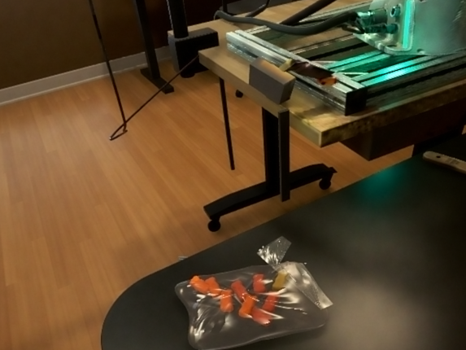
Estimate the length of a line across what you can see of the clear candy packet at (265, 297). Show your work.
Physical size: about 14.2 cm
Opposite edges: (187, 333), (312, 276)
Size in the image = sqrt((312 - 187)^2 + (333 - 276)^2) = 137 px
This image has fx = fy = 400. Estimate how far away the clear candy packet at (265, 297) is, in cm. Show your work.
Distance from the camera = focal length * physical size / size in the image = 400 * 14.2 / 137 = 41.5 cm
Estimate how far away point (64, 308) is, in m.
1.354
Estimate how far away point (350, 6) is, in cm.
97.0
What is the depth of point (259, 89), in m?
0.720
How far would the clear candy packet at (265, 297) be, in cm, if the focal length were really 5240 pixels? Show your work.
Distance from the camera = focal length * physical size / size in the image = 5240 * 14.2 / 137 = 543.1 cm
